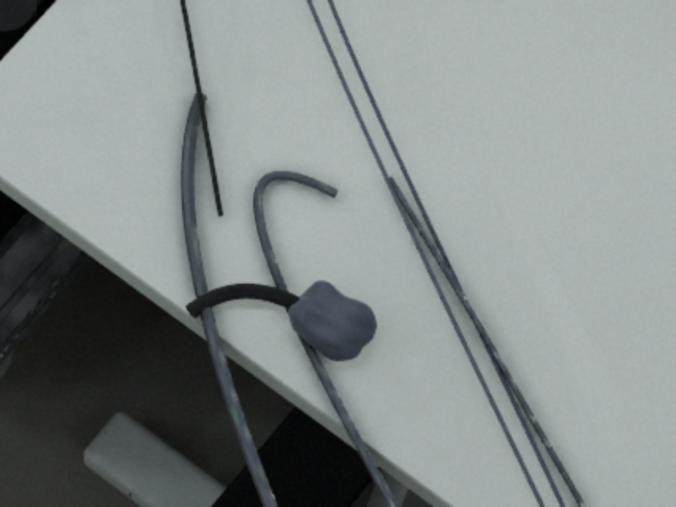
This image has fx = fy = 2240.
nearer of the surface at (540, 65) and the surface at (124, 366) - the surface at (540, 65)
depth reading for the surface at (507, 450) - 1.3 m
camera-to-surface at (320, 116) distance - 1.4 m
